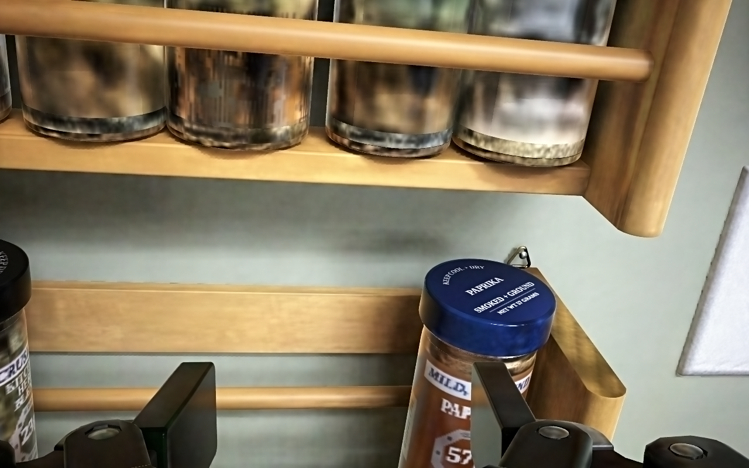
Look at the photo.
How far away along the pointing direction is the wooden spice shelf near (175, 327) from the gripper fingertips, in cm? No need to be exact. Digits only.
15
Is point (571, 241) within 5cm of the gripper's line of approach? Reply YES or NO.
NO
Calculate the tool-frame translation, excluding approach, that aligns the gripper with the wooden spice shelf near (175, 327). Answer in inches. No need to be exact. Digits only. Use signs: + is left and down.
+3, +1
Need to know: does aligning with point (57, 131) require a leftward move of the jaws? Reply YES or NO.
YES
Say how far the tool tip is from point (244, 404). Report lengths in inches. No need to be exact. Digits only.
6
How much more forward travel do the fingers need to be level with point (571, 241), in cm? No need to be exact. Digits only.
17
